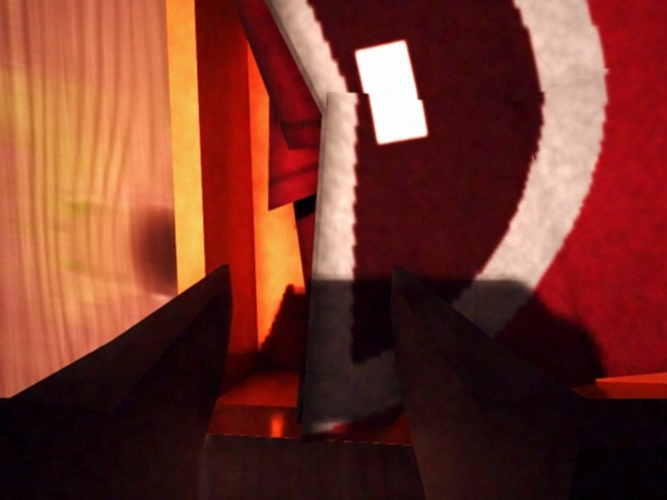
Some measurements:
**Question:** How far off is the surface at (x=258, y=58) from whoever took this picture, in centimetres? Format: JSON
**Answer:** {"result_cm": 15.7}

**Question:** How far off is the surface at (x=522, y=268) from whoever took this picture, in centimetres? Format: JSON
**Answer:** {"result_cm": 15.2}

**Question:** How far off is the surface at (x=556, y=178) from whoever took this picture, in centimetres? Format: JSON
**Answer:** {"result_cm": 15.1}

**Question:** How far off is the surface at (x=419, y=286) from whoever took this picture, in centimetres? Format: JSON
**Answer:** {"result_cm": 12.1}

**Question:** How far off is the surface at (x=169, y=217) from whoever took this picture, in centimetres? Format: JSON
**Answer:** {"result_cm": 20.7}

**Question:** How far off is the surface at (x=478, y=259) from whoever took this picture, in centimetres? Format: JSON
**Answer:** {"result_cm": 15.1}

